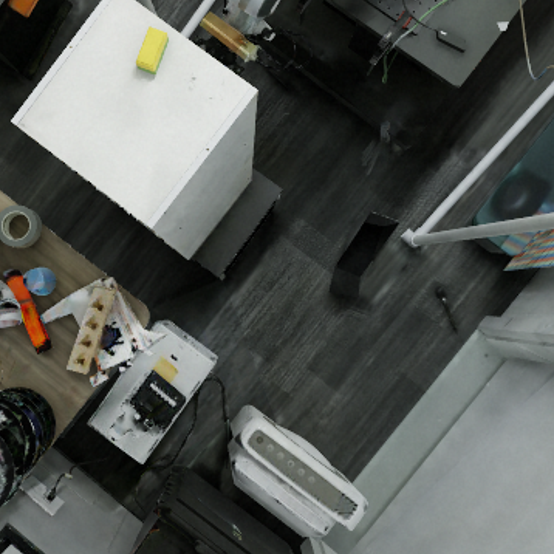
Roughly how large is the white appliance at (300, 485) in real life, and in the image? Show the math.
True size ≈ 42.8 cm
Edge pixels: (232, 433), (354, 527)
Size in pixels = √((354 − 232)² + (527 − 433)²) = 154 px
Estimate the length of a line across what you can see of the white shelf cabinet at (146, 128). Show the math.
True size ≈ 29.9 cm
Edge pixels: (99, 191), (205, 51)
Size in pixels = √((205 − 99)² + (191 − 51)²) = 176 px
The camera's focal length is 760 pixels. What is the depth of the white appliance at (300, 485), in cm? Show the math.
Distance from the camera = focal length × true size ÷ size in pixels = 760 × 42.8 ÷ 154 = 211.2 cm
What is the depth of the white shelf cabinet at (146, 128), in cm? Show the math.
Distance from the camera = focal length × true size ÷ size in pixels = 760 × 29.9 ÷ 176 = 129.1 cm
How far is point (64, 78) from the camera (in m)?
1.323
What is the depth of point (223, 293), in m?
2.681
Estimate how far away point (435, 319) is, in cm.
261.3
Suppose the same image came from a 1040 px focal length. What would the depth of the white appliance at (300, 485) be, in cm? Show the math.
Distance from the camera = focal length × true size ÷ size in pixels = 1040 × 42.8 ÷ 154 = 289.0 cm
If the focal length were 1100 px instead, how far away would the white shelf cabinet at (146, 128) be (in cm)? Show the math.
Distance from the camera = focal length × true size ÷ size in pixels = 1100 × 29.9 ÷ 176 = 186.9 cm
